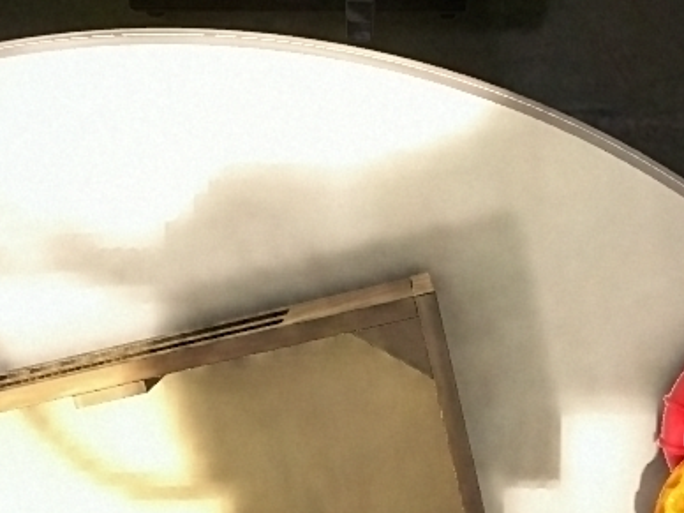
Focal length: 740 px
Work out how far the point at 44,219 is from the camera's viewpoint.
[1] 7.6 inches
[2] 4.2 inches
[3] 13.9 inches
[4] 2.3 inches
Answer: [3] 13.9 inches
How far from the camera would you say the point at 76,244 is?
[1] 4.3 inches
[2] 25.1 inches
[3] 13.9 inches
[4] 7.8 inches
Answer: [3] 13.9 inches
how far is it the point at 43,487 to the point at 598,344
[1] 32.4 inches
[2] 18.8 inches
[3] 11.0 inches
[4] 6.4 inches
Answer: [3] 11.0 inches
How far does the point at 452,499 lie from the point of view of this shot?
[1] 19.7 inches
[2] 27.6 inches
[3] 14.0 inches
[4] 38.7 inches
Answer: [3] 14.0 inches
